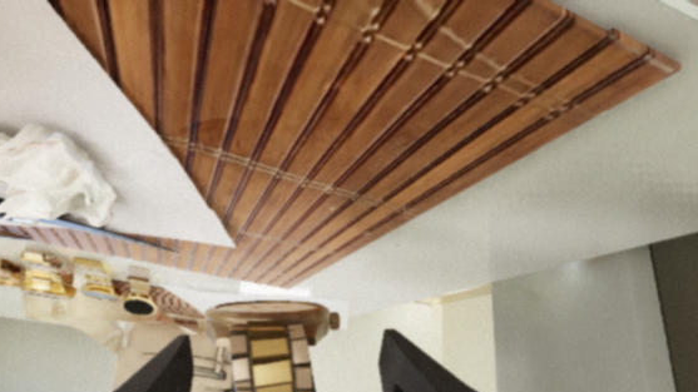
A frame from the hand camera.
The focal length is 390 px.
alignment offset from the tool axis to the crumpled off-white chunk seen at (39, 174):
0.088m left, then 0.035m up.
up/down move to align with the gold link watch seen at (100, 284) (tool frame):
0.170m down.
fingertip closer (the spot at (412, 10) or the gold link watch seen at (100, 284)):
The spot at (412, 10).
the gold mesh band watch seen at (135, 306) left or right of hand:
Left.
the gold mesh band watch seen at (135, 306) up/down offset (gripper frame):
0.218m down.
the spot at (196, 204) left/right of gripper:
Left.
